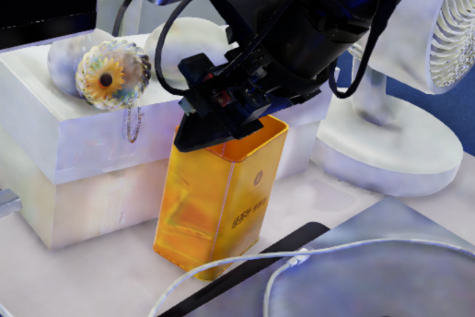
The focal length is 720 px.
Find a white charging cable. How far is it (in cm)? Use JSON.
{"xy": [298, 255], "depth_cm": 56.8}
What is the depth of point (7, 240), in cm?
56.2
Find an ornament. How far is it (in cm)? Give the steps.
Position in the image: (91, 54)
Endpoints: (86, 101), (131, 42)
Size in pixels = sqrt((131 - 86)^2 + (101 - 42)^2) = 74 px
Actual size: about 5.3 cm
Depth = focal length * actual size / size in pixels = 720 * 5.3 / 74 = 51.6 cm
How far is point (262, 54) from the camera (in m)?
0.429
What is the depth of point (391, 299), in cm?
55.7
